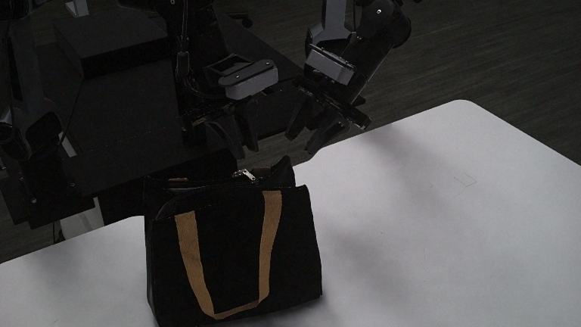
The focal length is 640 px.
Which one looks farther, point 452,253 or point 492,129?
point 492,129

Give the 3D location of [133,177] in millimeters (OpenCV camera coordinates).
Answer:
(-300, 27, 1223)

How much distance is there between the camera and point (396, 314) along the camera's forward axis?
0.955m

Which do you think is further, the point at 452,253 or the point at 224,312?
the point at 452,253

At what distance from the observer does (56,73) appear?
1612 mm

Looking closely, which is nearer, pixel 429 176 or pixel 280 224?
pixel 280 224

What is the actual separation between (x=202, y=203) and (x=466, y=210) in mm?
510

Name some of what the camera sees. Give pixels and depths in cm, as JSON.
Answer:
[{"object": "black bag", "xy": [203, 257], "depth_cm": 88.6}]

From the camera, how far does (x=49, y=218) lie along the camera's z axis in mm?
1172

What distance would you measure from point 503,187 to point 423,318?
0.373m

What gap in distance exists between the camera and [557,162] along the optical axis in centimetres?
126.2

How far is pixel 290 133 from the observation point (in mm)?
974

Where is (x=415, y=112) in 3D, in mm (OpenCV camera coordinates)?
(561, -229, 2866)

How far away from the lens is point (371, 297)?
983 millimetres

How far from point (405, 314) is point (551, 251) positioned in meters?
0.289

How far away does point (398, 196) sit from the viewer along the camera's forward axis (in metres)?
1.185

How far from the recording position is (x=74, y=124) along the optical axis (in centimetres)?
140.8

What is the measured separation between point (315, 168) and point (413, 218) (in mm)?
229
